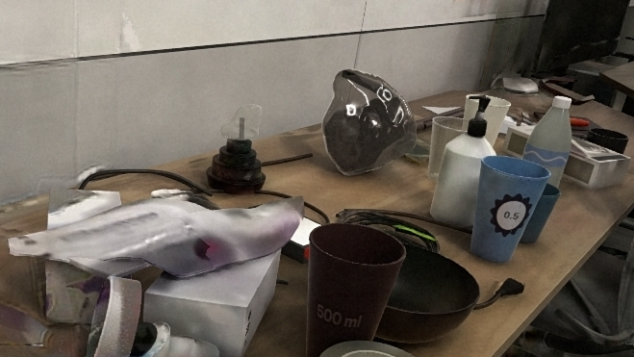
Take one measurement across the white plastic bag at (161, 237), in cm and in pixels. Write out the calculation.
Real size ≈ 30.7 cm
Edges: (6, 239), (292, 236)
Apparent size = √((292 - 6)² + (239 - 236)²) = 286 px
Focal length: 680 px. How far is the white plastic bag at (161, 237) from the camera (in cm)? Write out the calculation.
Depth = focal length × real size / apparent size = 680 × 30.7 / 286 = 73.0 cm
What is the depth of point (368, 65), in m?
1.622
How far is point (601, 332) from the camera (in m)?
1.226
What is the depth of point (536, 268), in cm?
95.0
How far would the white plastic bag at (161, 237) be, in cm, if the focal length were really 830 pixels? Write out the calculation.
Depth = focal length × real size / apparent size = 830 × 30.7 / 286 = 89.1 cm
